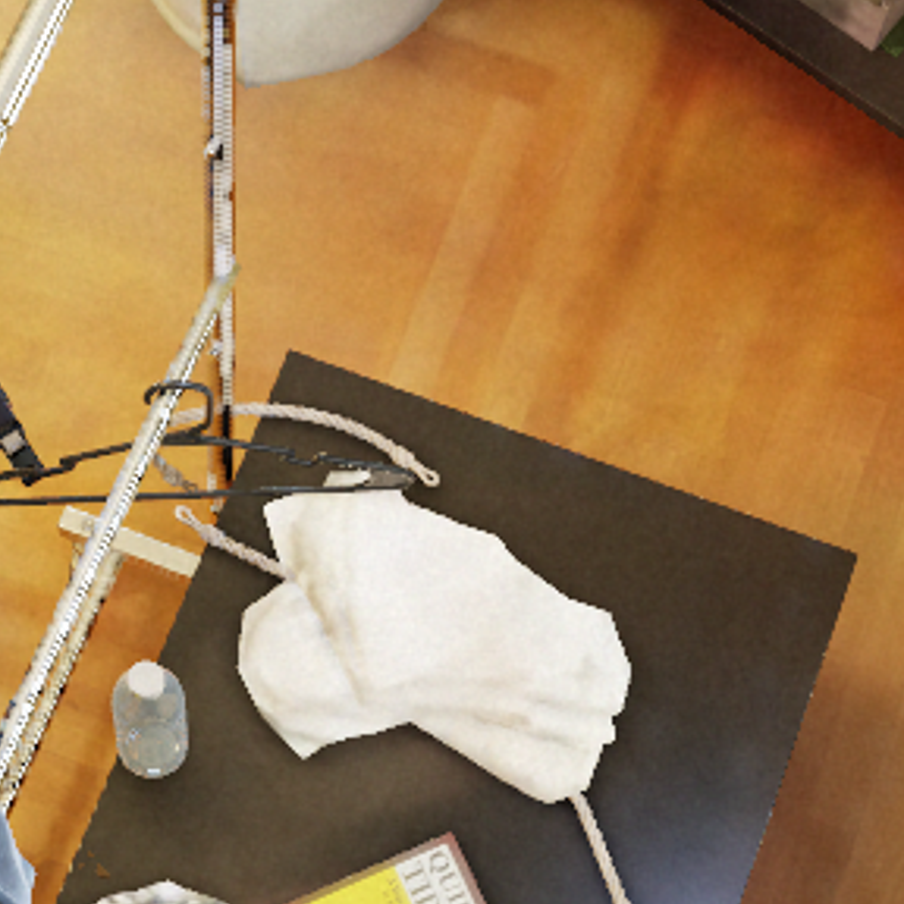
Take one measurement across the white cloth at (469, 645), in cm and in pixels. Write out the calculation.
Actual size ≈ 34.1 cm
Opposite edges: (248, 606), (630, 674)
Size in the image = sqrt((630 - 248)^2 + (674 - 606)^2) = 388 px
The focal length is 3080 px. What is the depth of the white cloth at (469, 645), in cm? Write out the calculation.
Distance from the camera = focal length * actual size / size in the image = 3080 * 34.1 / 388 = 270.7 cm
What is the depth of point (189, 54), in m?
3.44
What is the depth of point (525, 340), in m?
3.35
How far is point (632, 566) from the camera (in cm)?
278.7
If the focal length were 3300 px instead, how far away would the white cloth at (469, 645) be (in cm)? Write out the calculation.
Distance from the camera = focal length * actual size / size in the image = 3300 * 34.1 / 388 = 290.0 cm
